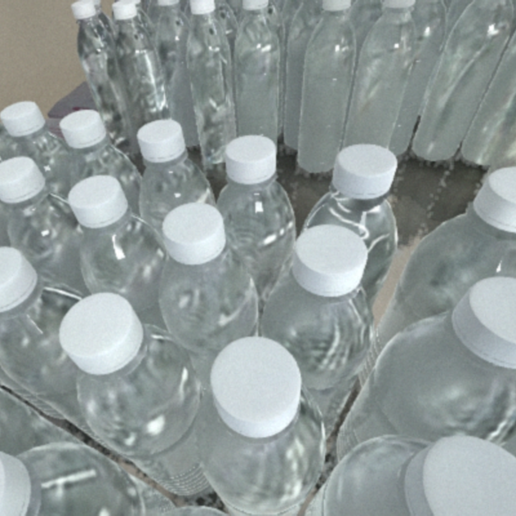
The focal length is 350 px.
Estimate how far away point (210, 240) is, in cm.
15.3
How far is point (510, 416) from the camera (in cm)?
12.8
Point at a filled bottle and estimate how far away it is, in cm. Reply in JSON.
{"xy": [254, 395], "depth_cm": 10.5}
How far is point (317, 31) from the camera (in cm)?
38.5
